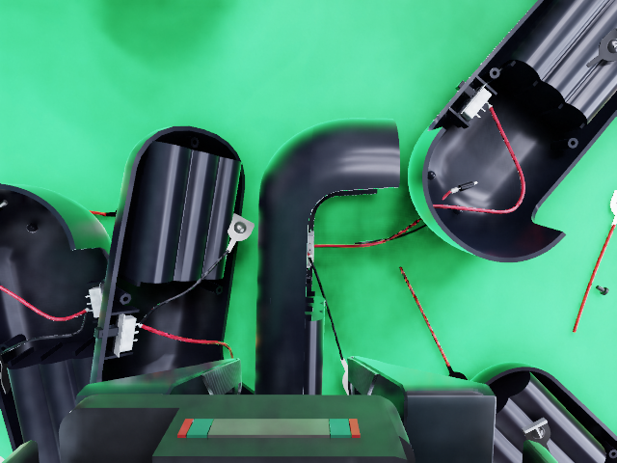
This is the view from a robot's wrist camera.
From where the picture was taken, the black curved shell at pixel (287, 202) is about 13.2 cm away.
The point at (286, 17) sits 18.1 cm from the camera.
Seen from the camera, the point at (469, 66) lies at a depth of 18.4 cm.
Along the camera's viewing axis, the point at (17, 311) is 18.3 cm out.
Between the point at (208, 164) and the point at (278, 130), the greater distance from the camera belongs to the point at (278, 130).
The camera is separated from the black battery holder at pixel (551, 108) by 16.8 cm.
